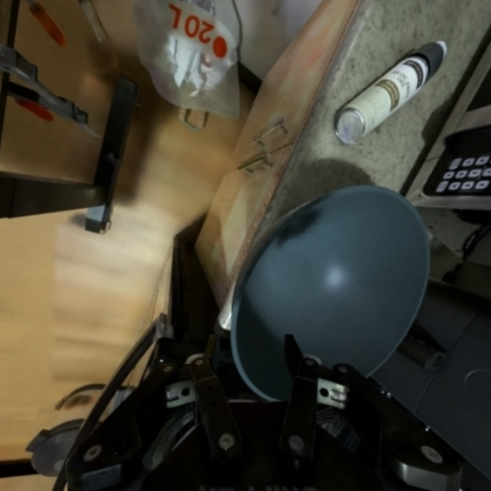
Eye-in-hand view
the white plastic bag measured width: 348 millimetres
the white plastic bag camera range: 689 millimetres
